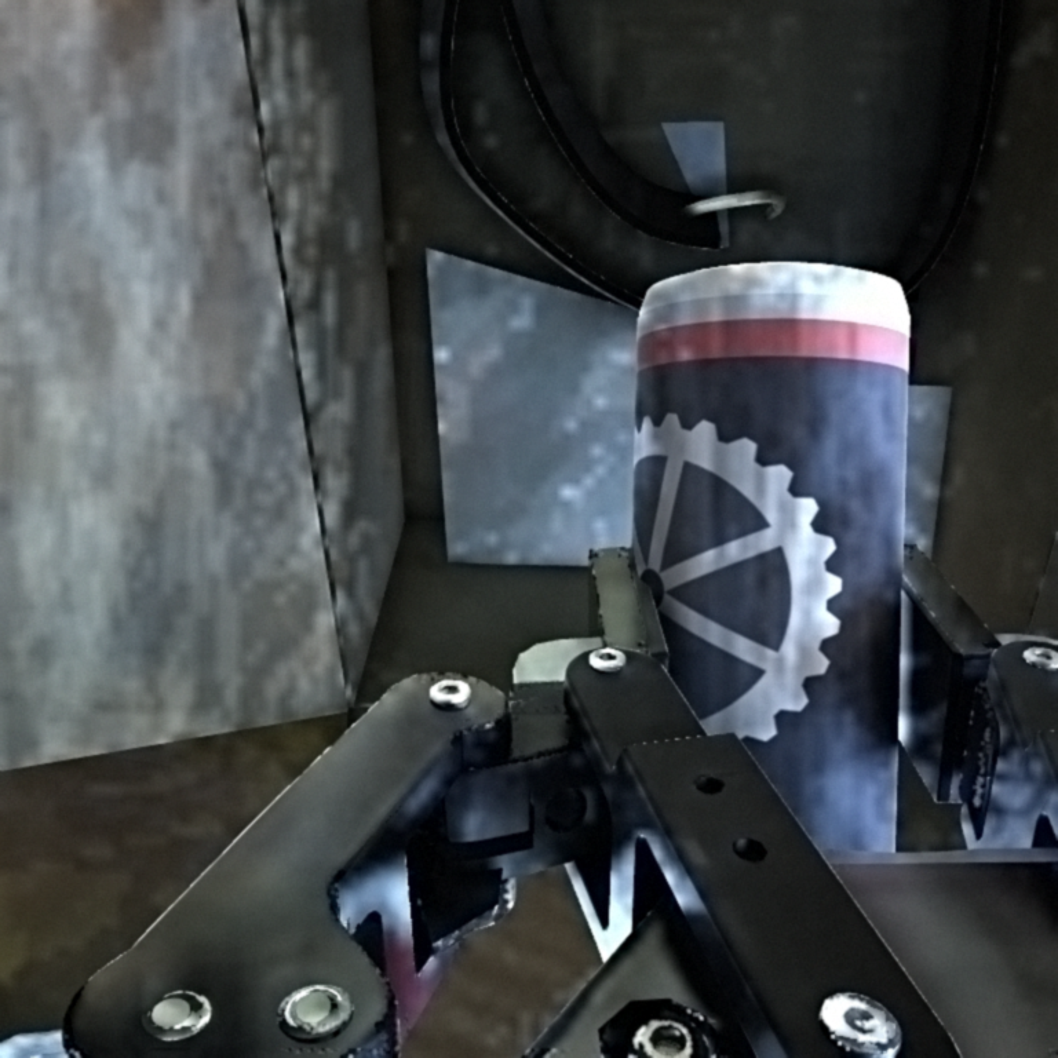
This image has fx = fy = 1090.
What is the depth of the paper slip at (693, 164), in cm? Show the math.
Actual size ~ 2.5 cm
Edges: (692, 122), (695, 195)
Apparent size = sqrt((695 - 692)**2 + (195 - 122)**2) = 73 px
Depth = focal length * actual size / apparent size = 1090 * 2.5 / 73 = 37.3 cm
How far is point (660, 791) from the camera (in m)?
0.095
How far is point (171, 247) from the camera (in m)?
0.262
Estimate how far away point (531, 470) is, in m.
0.426
